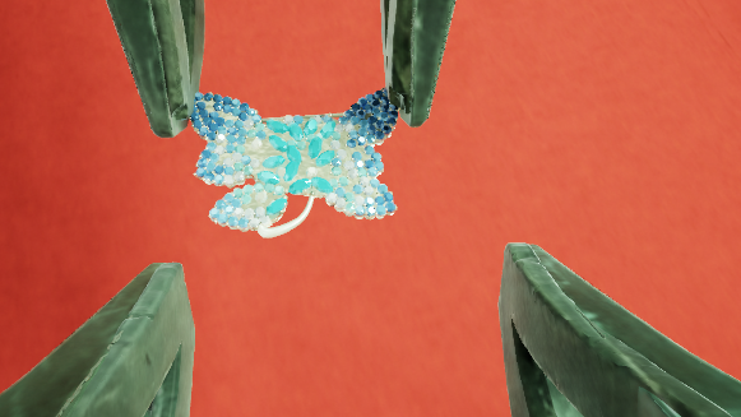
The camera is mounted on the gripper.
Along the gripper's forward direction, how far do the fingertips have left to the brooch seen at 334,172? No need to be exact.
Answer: 2 cm from the fingertips.
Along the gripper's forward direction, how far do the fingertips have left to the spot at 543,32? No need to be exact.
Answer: 20 cm from the fingertips.
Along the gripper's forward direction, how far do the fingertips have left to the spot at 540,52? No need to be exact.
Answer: 19 cm from the fingertips.
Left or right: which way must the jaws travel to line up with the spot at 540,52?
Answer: From what I can see, right.
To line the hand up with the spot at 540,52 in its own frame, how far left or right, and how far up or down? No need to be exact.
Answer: It's 10 cm right and 5 cm down.
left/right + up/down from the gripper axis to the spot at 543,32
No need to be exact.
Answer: It's 11 cm right and 4 cm down.
